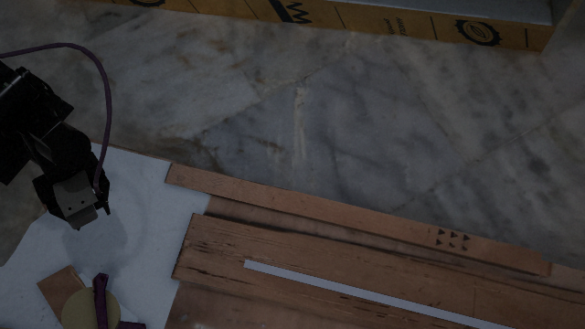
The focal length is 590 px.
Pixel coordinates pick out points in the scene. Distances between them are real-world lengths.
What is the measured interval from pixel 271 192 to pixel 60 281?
16.91 inches

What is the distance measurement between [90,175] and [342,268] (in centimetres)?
48.1

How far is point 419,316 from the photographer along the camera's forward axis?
1.059 metres

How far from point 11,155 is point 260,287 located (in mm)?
565

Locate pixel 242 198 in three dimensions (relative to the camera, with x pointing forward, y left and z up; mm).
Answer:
(1166, 99, -68)

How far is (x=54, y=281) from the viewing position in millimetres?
1092

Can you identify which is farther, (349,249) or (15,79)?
(349,249)

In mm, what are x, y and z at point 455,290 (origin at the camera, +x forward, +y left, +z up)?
(1075, -299, -230)

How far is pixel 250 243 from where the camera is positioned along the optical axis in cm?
111.8

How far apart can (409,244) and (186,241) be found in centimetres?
42.4

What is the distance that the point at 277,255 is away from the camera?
43.63 inches

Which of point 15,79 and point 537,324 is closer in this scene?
point 15,79

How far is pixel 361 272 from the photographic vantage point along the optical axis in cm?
109.2

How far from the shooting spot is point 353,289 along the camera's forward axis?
3.538 ft

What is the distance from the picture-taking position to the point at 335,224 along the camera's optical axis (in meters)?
1.141

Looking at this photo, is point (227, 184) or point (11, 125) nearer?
point (11, 125)

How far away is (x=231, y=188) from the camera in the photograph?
1175mm
